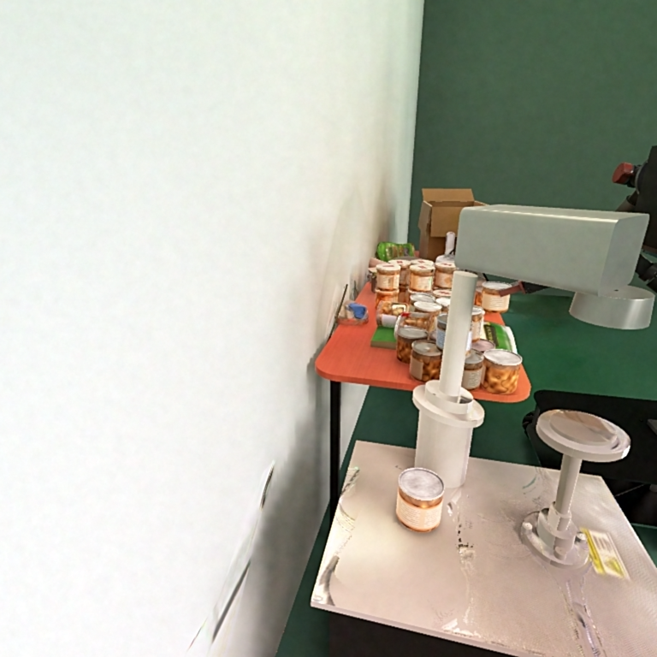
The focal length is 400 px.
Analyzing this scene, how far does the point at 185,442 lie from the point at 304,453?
65.4 centimetres

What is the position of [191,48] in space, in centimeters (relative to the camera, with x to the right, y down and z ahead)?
(-17.0, -34.6, 49.7)

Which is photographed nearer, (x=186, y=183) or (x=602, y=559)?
(x=186, y=183)

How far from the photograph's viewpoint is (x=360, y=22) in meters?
1.349

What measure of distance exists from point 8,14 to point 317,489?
135.9 cm

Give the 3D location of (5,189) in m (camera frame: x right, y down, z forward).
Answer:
(-0.242, -0.104, 0.301)

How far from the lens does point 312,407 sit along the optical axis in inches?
47.93

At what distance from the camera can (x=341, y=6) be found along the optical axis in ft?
3.660

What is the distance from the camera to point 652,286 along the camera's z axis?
1010mm

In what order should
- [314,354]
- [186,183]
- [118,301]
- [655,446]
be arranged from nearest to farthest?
[118,301] < [186,183] < [314,354] < [655,446]

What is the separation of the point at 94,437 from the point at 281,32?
2.480 ft

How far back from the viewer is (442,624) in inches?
22.96

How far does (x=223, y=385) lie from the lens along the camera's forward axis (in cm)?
66.0

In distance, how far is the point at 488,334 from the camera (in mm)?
1218

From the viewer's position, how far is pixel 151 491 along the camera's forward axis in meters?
0.504

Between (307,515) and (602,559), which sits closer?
(602,559)

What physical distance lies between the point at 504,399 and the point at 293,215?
646 mm

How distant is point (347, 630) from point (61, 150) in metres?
0.829

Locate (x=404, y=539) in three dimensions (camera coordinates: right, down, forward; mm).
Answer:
(136, 379, 723)

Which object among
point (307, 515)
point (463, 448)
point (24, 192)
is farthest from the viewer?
point (307, 515)

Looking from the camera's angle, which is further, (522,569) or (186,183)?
(522,569)

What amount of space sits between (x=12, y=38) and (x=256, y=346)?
544 millimetres

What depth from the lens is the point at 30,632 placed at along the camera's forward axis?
0.357 metres
